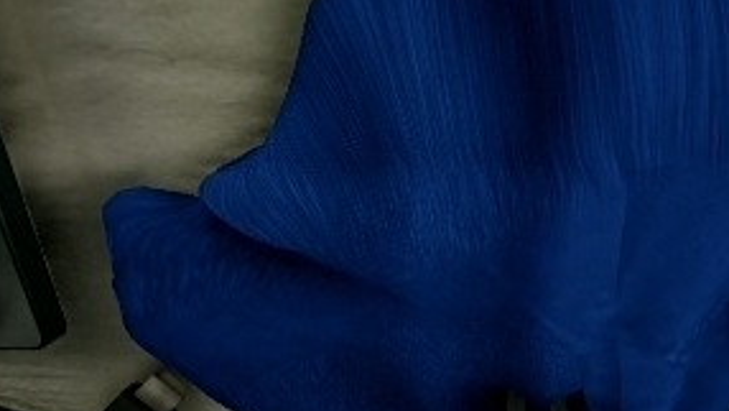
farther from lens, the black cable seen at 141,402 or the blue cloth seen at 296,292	the black cable
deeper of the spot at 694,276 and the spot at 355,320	the spot at 355,320
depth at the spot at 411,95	4.5 in
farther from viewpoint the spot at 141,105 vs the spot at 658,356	the spot at 141,105
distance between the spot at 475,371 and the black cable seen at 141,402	4.9 in
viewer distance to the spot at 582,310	4.0 in
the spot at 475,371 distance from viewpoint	4.5 in
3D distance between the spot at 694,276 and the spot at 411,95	2.8 in
